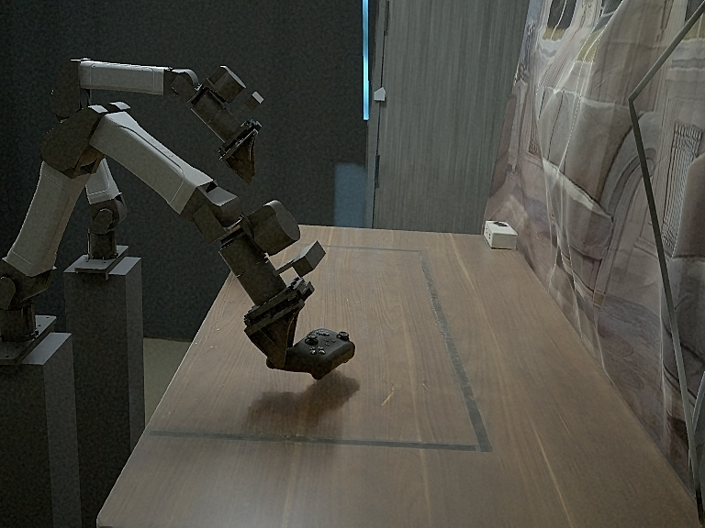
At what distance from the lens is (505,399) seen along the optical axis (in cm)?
127.9

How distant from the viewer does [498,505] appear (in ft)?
3.24

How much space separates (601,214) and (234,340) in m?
0.69

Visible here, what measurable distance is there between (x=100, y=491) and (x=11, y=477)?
2.003 ft

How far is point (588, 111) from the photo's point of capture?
55.09 inches

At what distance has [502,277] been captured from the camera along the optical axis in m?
1.93

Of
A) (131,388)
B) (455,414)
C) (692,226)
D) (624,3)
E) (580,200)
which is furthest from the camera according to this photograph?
(131,388)

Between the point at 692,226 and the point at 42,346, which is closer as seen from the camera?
the point at 692,226

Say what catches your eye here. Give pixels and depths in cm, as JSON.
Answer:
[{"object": "black controller", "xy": [318, 362], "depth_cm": 122.4}, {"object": "white box", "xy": [507, 238], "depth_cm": 216.4}]

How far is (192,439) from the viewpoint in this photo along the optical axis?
3.624ft

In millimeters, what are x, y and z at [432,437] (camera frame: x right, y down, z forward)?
(116, 251, 1145)

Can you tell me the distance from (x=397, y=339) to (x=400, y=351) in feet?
0.19

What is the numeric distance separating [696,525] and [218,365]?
763 millimetres

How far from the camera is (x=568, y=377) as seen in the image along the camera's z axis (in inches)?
54.15

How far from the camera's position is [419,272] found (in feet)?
6.32

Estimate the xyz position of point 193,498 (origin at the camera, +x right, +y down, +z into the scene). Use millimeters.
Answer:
(-195, 286, 969)

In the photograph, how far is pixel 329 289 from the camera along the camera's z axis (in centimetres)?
176.8

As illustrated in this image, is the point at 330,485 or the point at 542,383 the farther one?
the point at 542,383
